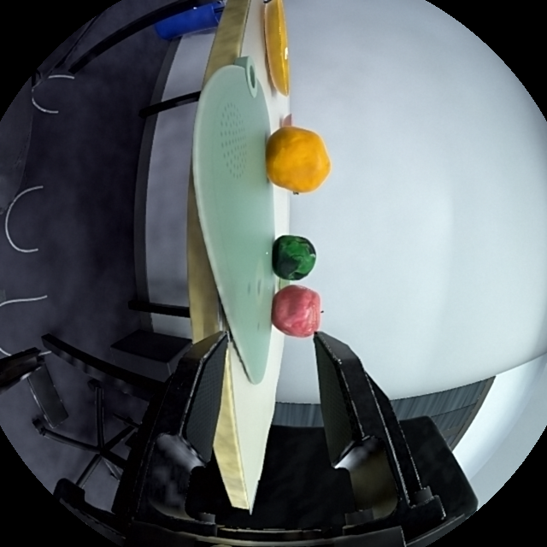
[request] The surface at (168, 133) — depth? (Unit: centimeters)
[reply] The range from the camera to the surface at (168, 133) is 85.9 centimetres.
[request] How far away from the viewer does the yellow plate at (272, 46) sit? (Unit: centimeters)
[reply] Along the camera's viewing axis, the yellow plate at (272, 46) is 15.5 centimetres out.
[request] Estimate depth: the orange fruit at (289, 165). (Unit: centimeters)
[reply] The orange fruit at (289, 165) sits 16.0 centimetres from the camera.
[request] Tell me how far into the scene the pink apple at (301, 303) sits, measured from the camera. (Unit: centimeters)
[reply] Seen from the camera, the pink apple at (301, 303) lies at a depth of 26.3 centimetres.
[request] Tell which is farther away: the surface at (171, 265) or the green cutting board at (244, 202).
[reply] From the camera's viewpoint, the farther of the surface at (171, 265) and the green cutting board at (244, 202) is the surface at (171, 265).
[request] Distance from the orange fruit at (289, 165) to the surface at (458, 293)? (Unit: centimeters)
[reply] The straight-line distance between the surface at (458, 293) and the orange fruit at (289, 165) is 114.4 centimetres.
